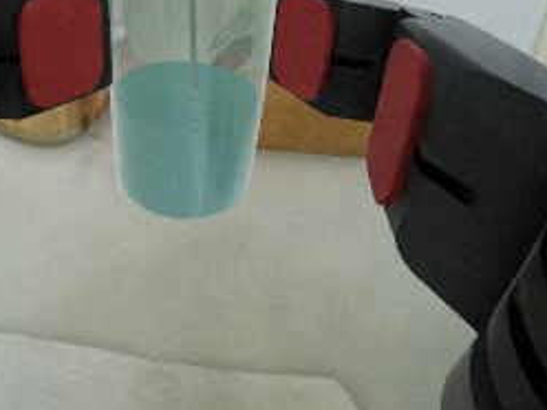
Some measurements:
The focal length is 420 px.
Who's farther from the camera here, pixel x=440, y=84 or pixel x=336, y=49?
A: pixel x=336, y=49
B: pixel x=440, y=84
A
How big is the depth gap between pixel x=95, y=386 and pixel x=283, y=5?
A: 35 mm
B: 88 mm
C: 56 mm
A
Depth comparison between pixel x=457, y=93 and pixel x=360, y=49: which is farther?
A: pixel x=360, y=49
B: pixel x=457, y=93
A
How far off is pixel x=444, y=146 from whoever took this picture?
A: 18 mm
B: 29 mm
C: 45 mm
D: 70 mm
D
